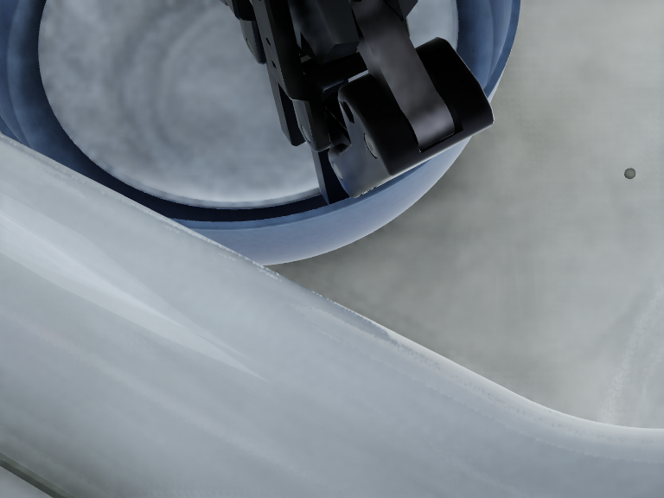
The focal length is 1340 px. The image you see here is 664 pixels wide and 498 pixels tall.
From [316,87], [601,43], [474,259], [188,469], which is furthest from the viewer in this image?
[601,43]

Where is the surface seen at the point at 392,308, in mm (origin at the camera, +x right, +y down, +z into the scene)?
(20, 19, 429)

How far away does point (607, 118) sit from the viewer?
0.454m

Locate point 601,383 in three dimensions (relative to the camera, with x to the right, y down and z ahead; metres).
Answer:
(0.083, 0.041, 0.409)

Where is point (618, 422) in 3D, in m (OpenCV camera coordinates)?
(0.086, 0.052, 0.400)

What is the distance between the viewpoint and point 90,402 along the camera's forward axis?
0.215 m

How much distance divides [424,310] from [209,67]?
0.379ft

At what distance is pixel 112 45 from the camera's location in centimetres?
45.9

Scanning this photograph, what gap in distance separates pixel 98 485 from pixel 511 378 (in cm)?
22.0

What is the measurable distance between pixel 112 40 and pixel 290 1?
0.556 feet

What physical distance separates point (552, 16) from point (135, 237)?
283 mm

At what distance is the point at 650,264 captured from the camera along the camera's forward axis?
428 millimetres

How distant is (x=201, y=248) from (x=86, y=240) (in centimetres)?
2.0

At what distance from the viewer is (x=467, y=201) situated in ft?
1.458

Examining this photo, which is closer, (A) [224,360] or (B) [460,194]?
(A) [224,360]

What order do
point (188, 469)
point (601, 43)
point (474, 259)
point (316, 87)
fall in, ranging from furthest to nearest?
point (601, 43), point (474, 259), point (316, 87), point (188, 469)

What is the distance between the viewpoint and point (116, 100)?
450mm

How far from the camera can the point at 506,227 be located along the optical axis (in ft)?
1.439

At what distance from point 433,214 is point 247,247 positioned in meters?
0.087

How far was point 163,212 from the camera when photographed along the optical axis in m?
0.439

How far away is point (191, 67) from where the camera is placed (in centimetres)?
46.4

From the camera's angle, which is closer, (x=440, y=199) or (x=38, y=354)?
(x=38, y=354)

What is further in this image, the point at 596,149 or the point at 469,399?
the point at 596,149
